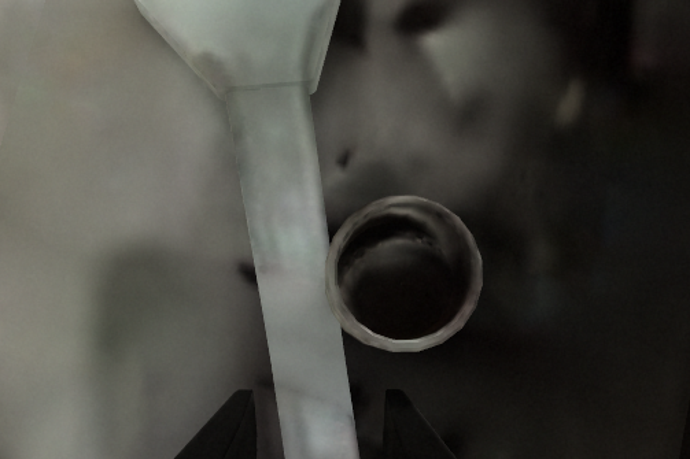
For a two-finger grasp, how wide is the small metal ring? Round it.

3 cm.

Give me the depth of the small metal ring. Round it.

13 cm.

